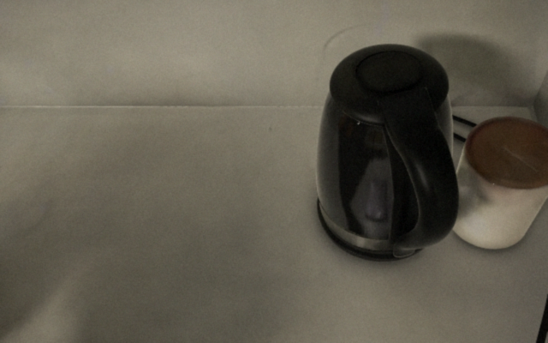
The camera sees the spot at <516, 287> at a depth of 50.9 centimetres.
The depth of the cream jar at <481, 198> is 47.7 centimetres.
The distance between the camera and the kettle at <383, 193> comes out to 45.0 centimetres.
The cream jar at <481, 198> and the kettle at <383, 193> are 11.8 centimetres apart.
